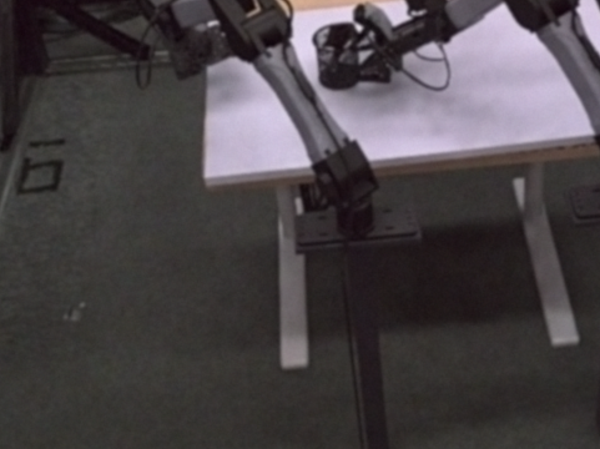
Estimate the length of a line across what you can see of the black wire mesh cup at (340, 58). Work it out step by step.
Actual size ~ 8.1 cm
Opposite edges: (316, 57), (359, 59)
Size in the image = sqrt((359 - 316)**2 + (59 - 57)**2) = 43 px
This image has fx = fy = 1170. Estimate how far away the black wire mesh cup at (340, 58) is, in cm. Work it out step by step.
Depth = focal length * actual size / size in the image = 1170 * 8.1 / 43 = 220.4 cm
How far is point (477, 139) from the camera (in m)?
2.103
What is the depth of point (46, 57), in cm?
349.5
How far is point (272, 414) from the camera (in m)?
2.461
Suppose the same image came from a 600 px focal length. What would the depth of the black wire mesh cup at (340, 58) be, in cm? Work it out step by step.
Depth = focal length * actual size / size in the image = 600 * 8.1 / 43 = 113.0 cm
